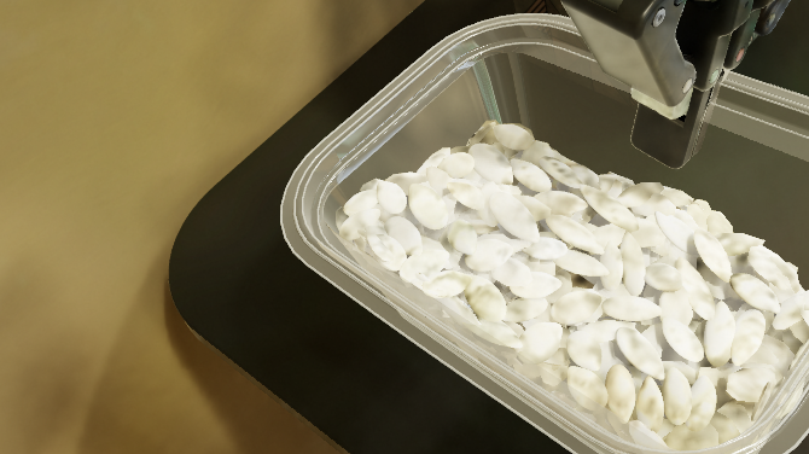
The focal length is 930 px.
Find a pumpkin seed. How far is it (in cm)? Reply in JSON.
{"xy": [626, 342], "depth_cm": 28.3}
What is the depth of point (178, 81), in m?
0.529
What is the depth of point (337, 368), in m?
0.453
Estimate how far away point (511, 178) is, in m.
0.339
